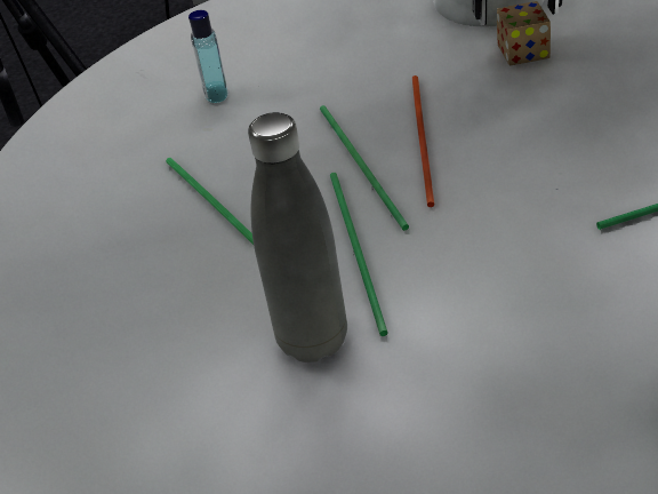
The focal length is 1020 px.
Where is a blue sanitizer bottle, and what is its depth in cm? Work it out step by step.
Location: (209, 79)
Edge pixels: (203, 37), (218, 102)
Size in pixels = √((218 - 203)² + (102 - 37)²) = 67 px
Real size ≈ 8.7 cm
Distance = focal length × real size / size in pixels = 1020 × 8.7 / 67 = 132.4 cm
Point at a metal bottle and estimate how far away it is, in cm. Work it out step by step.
Location: (287, 261)
Edge pixels: (258, 265), (335, 250)
Size in pixels = √((335 - 258)² + (265 - 250)²) = 78 px
Real size ≈ 6.8 cm
Distance = focal length × real size / size in pixels = 1020 × 6.8 / 78 = 88.9 cm
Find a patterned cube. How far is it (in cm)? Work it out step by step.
Location: (520, 37)
Edge pixels: (518, 4), (529, 61)
Size in pixels = √((529 - 518)² + (61 - 4)²) = 58 px
Real size ≈ 7.3 cm
Distance = focal length × real size / size in pixels = 1020 × 7.3 / 58 = 128.4 cm
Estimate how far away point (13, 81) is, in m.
2.795
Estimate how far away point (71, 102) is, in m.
1.321
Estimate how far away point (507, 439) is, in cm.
85.9
